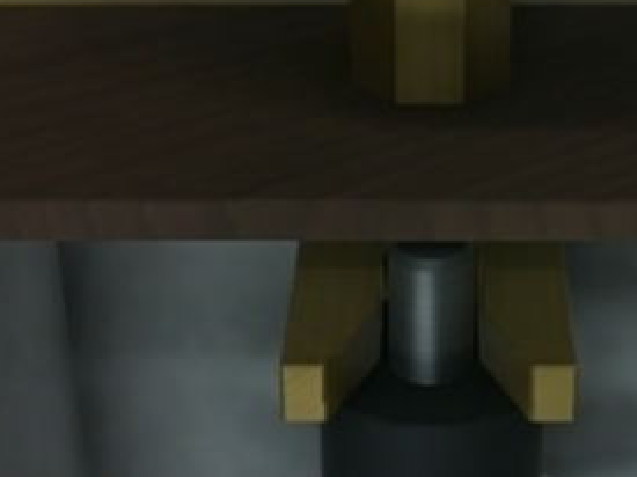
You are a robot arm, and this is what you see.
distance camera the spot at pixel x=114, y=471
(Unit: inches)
8.7 in.

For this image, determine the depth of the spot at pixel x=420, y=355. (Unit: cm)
15.3 cm.

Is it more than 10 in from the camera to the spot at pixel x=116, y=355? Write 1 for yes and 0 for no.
0

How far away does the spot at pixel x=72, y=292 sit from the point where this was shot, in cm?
20.8 cm.

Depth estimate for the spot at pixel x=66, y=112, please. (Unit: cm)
16.5 cm.

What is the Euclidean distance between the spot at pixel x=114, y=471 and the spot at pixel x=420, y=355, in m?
0.080 m.

